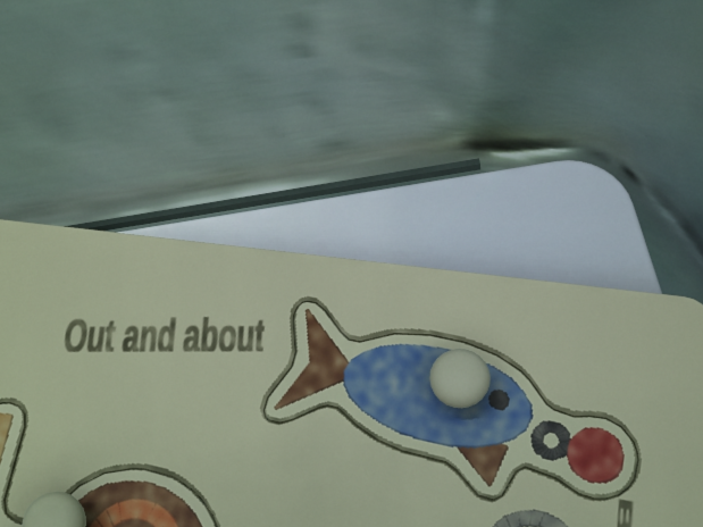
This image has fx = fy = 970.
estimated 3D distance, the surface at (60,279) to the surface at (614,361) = 11.6 centimetres.
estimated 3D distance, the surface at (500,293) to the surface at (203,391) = 6.3 centimetres.
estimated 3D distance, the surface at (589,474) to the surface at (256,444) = 6.4 centimetres.
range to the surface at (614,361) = 19.0 centimetres.
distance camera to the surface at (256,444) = 18.9 centimetres.
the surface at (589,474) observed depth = 18.2 centimetres.
